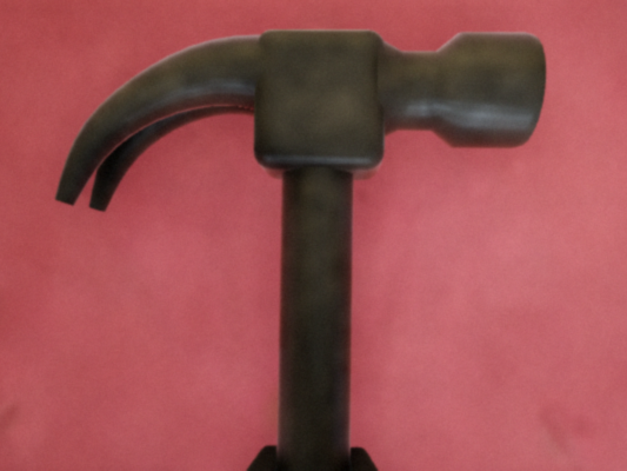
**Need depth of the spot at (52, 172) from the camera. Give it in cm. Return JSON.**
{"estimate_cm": 12.2}

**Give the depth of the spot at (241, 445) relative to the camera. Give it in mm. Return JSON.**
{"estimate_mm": 121}

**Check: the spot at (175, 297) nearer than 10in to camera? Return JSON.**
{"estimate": true}

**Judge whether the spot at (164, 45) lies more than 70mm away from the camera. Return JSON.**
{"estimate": true}

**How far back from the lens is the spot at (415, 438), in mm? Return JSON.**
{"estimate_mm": 120}

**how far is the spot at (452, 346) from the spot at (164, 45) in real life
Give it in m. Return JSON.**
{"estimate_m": 0.100}

